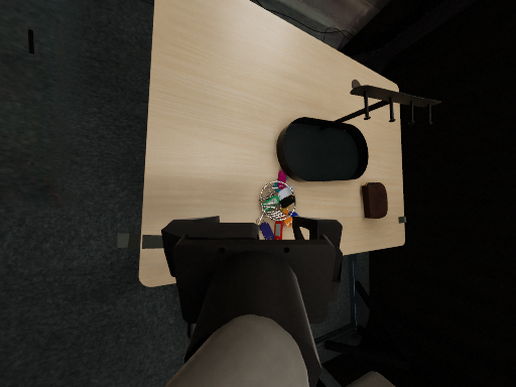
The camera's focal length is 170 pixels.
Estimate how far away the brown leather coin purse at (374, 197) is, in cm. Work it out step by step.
Actual size ≈ 10.7 cm
Edge pixels: (374, 182), (374, 218)
Size in the image = 218 - 182 = 36 px
Depth = focal length * actual size / size in the image = 170 * 10.7 / 36 = 50.5 cm
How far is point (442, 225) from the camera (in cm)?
119.5
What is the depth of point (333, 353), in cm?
136.3
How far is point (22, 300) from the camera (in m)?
0.678
